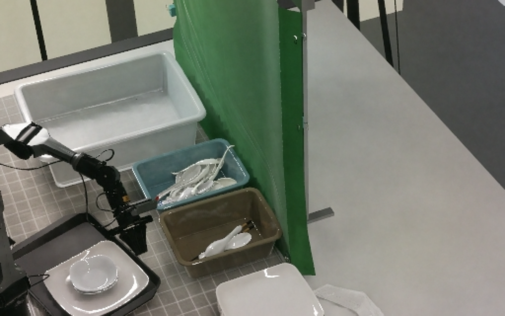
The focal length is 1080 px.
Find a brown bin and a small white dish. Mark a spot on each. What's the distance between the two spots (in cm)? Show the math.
Brown bin: at (177, 223), depth ≈ 302.2 cm
Small white dish: at (85, 269), depth ≈ 293.0 cm
Difference across the image ≈ 27.0 cm
Depth difference = 302.2 - 293.0 = 9.2 cm
Straight-line distance = √(difference across the image² + depth difference²) = √(27.0² + 9.2²) = 28.5 cm
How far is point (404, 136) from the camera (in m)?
3.361
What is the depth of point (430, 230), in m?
3.038
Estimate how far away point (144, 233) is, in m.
2.950
